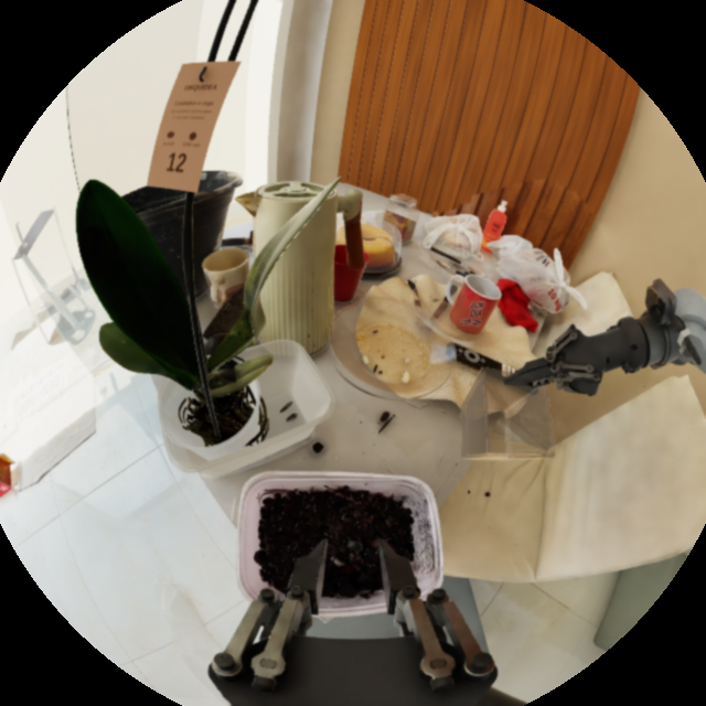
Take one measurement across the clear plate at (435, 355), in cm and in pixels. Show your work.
Actual size ≈ 22.1 cm
Edges: (332, 325), (455, 366)
Size in pixels = √((455 − 332)² + (366 − 325)²) = 130 px
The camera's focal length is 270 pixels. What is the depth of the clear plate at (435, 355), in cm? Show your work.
Depth = focal length × actual size ÷ size in pixels = 270 × 22.1 ÷ 130 = 45.9 cm
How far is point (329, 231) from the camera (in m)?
0.311
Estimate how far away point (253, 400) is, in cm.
28.6
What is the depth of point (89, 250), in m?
0.147
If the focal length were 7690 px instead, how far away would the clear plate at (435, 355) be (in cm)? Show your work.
Depth = focal length × actual size ÷ size in pixels = 7690 × 22.1 ÷ 130 = 1307.3 cm
